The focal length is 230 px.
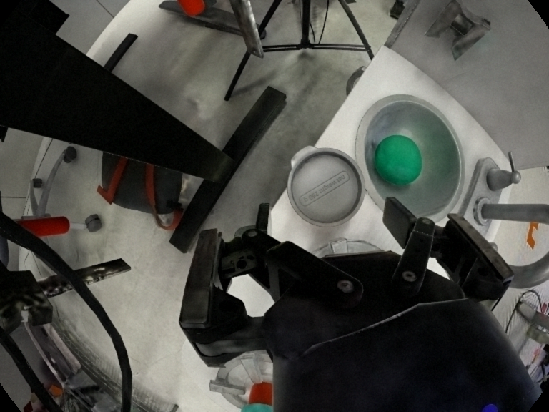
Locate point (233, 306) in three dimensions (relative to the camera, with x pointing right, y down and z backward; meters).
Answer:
(-0.015, 0.035, -0.073)

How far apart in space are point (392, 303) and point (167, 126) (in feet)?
1.072

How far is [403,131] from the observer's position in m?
0.274

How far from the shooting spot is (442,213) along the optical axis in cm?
22.3

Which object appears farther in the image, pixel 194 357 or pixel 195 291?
pixel 194 357

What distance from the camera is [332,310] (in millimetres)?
69

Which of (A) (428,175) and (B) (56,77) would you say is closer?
(B) (56,77)

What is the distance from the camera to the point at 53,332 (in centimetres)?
60.5

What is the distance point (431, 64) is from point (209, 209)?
64.9cm

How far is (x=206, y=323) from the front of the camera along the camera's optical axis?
6.2cm

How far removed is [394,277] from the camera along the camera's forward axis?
0.072 meters

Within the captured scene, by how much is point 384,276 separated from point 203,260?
0.246 ft

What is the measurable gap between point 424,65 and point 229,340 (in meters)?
0.352

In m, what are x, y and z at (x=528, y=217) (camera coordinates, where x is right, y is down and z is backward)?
(0.258, 0.012, -0.121)

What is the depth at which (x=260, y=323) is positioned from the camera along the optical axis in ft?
0.240

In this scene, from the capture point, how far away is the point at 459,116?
0.223 m

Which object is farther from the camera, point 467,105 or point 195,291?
point 467,105
